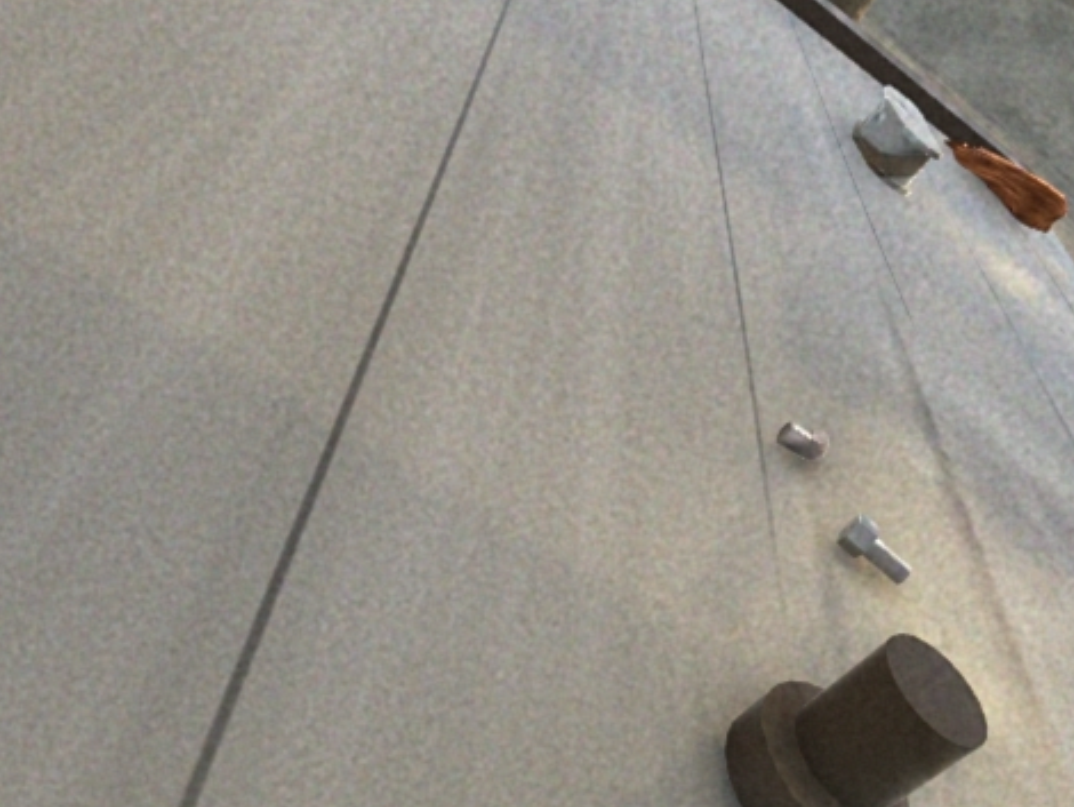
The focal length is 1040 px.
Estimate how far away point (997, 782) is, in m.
0.27
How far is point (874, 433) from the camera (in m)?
0.39
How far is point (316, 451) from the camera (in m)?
0.20
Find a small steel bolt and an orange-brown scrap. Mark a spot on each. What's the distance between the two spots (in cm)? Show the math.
Small steel bolt: pixel (860, 538), depth ≈ 30.1 cm
Orange-brown scrap: pixel (1020, 200), depth ≈ 91.1 cm
Offset across the image ≈ 41.8 cm
Depth offset = 91.1 - 30.1 = 61.0 cm
Total distance = sqrt(offset across the image^2 + depth offset^2) = sqrt(41.8^2 + 61.0^2) = 73.9 cm
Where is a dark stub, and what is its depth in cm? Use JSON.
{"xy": [819, 778], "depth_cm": 20.3}
